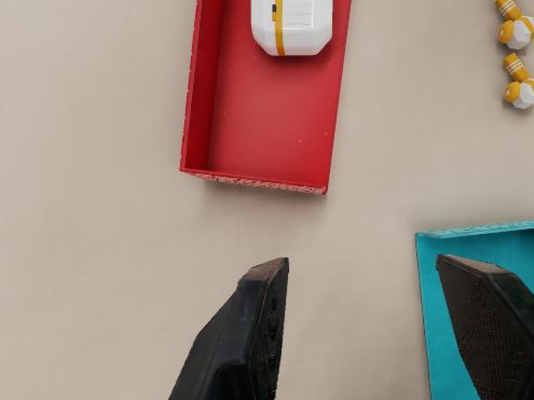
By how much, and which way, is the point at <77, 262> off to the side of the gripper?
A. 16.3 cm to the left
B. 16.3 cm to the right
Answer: A.
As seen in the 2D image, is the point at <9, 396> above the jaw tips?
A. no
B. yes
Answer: A.
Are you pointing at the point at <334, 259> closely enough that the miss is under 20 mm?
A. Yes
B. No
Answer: B.
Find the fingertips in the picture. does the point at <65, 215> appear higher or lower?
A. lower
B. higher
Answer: B.
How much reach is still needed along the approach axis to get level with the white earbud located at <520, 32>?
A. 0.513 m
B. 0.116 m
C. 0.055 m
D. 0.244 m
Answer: B.
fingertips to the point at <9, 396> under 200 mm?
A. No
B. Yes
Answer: A.
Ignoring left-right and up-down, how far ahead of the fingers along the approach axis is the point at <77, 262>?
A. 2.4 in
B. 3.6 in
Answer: A.
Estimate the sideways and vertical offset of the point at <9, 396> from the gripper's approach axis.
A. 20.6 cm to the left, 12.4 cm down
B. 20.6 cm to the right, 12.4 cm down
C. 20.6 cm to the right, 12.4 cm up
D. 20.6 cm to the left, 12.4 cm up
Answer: A.
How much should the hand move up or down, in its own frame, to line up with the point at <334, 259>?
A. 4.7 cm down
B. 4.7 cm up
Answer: A.
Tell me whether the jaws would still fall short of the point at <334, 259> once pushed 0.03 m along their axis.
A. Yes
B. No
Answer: A.
